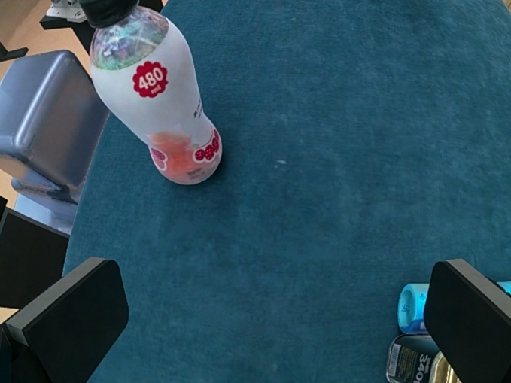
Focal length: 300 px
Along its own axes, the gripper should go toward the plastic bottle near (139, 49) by 2.9 inches left and 3.4 inches up.
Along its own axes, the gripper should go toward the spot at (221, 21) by 3.5 inches left and 7.9 inches up.
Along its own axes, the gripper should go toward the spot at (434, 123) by 7.4 inches right and 2.0 inches up.
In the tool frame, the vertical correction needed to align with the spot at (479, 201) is 1.4 inches down.
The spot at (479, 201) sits 12.0 inches from the gripper's fingertips.
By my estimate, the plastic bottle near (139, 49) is 5.4 inches from the camera.
